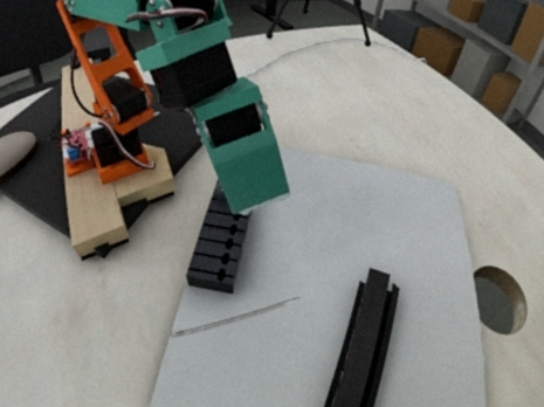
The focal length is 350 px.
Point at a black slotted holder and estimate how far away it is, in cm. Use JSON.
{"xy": [211, 247], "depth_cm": 28.4}
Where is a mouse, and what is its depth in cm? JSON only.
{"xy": [0, 156], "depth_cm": 32.6}
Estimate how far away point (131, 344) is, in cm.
26.0
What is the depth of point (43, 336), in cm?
25.3
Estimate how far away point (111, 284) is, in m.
0.290
